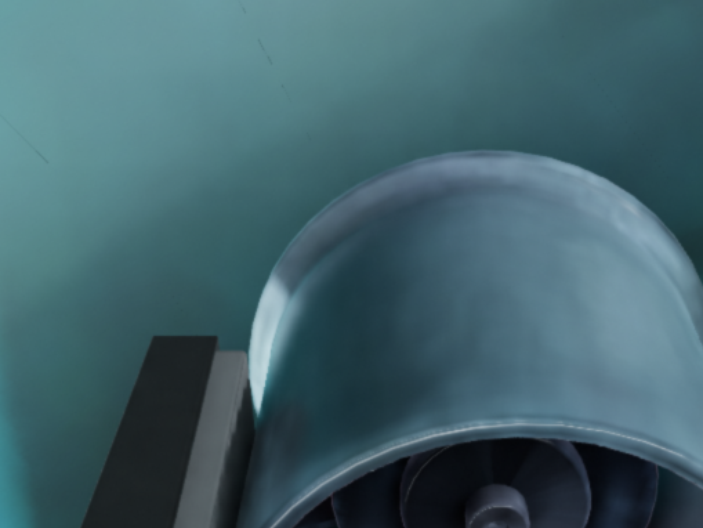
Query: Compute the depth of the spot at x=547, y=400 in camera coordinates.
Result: 3.5 in
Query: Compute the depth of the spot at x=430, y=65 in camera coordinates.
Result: 6.9 in
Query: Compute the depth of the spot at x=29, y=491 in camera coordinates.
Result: 8.3 in
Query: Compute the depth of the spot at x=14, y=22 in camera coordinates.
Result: 6.9 in
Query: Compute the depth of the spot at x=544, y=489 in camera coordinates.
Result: 4.6 in
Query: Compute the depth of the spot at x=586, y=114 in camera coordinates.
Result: 7.0 in
